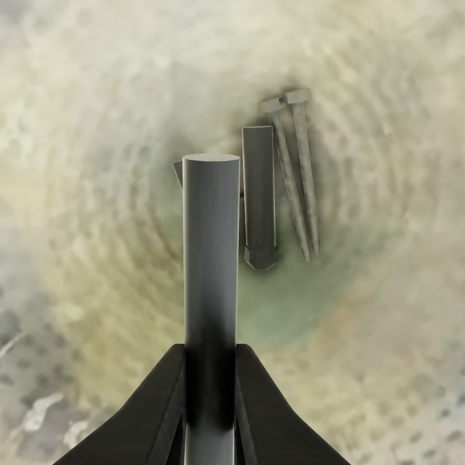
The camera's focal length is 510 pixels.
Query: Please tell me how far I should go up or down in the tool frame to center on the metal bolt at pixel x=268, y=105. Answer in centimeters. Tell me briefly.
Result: Move 2.0 centimeters up.
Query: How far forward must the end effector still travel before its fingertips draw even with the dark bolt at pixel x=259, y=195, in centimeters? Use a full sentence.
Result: Along the gripper's pointing direction, the dark bolt at pixel x=259, y=195 lies ahead of the fingertips by 15.2 centimeters.
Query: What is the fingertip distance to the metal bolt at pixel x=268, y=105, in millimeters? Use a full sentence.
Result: The gap from the gripper tips to the metal bolt at pixel x=268, y=105 is around 167 millimeters.
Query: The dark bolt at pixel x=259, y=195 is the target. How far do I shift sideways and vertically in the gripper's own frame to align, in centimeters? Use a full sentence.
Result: Move the gripper 2.1 centimeters to the right and 2.3 centimeters down.
